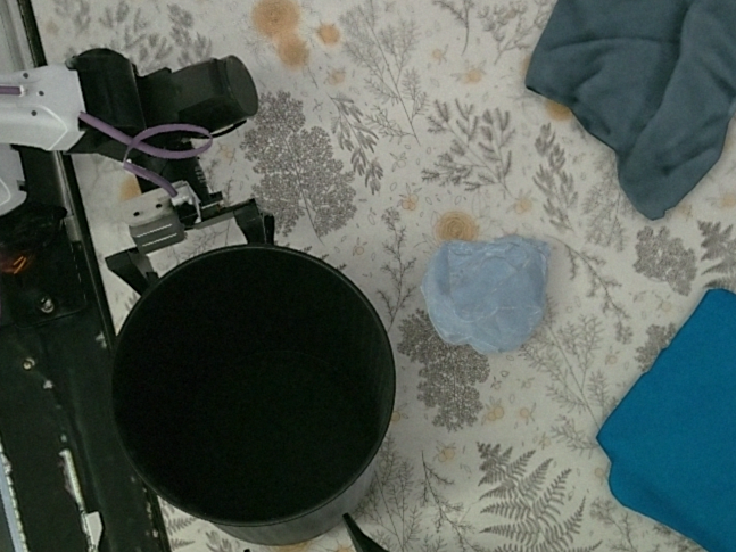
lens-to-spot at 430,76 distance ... 2.31 meters
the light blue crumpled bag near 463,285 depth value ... 2.19 meters
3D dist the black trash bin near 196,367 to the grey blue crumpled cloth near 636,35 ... 0.53 meters
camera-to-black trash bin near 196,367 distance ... 2.19 meters
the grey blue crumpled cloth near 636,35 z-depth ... 2.30 meters
